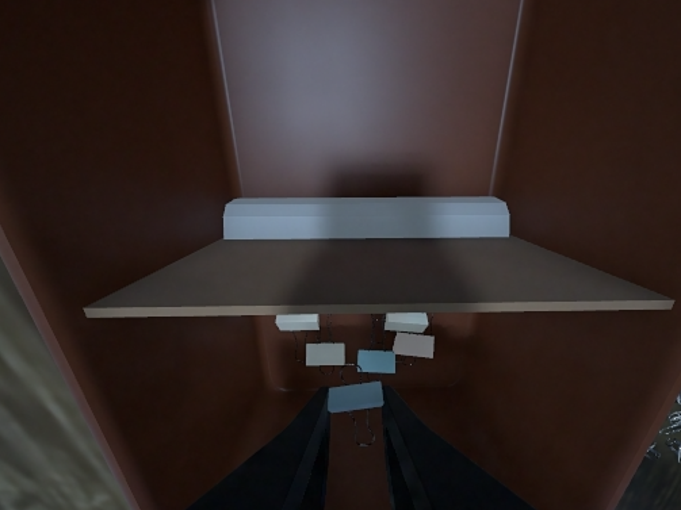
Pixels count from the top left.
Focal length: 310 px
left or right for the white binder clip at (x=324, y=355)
left
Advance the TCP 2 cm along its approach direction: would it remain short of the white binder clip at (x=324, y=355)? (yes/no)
yes
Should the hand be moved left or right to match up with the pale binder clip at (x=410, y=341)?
right
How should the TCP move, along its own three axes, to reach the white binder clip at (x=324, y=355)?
left 1.6 cm, down 1.1 cm, forward 4.5 cm
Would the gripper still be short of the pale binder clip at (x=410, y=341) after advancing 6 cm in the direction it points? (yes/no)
no
